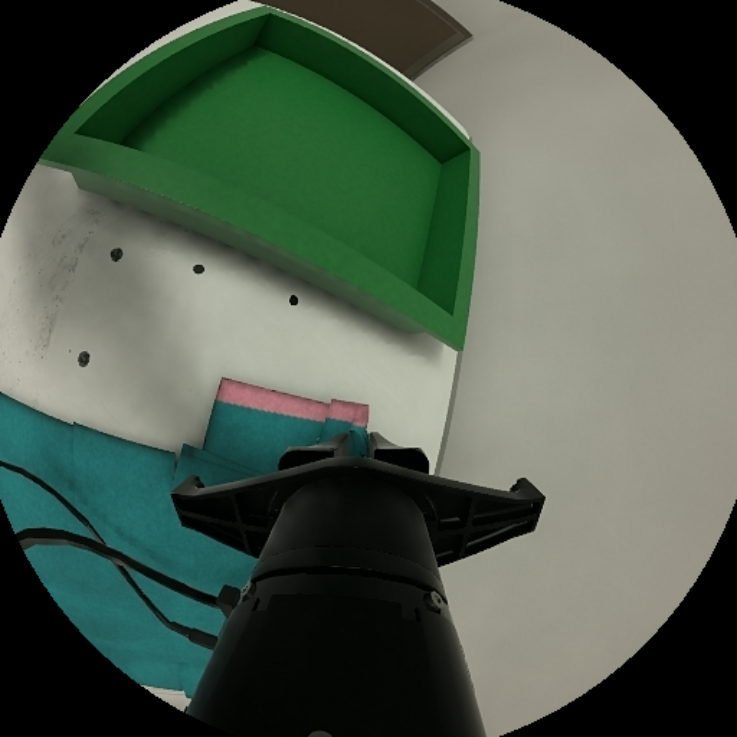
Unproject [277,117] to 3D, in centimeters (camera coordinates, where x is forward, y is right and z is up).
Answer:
(16.3, -8.5, 23.5)

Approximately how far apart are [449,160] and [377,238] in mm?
204

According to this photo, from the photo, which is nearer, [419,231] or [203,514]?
[203,514]

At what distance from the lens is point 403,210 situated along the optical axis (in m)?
0.251

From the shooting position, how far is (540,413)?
222mm

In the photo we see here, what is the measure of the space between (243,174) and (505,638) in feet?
1.624

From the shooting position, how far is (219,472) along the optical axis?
5.96 inches

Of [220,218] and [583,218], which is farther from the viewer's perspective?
[583,218]

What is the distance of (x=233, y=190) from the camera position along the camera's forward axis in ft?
0.359

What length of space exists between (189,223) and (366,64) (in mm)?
273

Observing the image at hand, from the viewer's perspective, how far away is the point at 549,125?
9.31 inches

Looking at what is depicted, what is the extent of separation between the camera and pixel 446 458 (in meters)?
0.298

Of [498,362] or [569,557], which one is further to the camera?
[498,362]

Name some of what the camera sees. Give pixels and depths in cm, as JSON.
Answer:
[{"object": "tub", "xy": [251, 115], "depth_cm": 14.9}]

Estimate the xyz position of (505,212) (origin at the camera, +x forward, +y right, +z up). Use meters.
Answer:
(0.301, 0.194, 0.220)

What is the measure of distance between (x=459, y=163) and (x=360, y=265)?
0.259 metres

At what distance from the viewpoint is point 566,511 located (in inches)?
6.74

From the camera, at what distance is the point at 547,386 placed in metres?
0.223
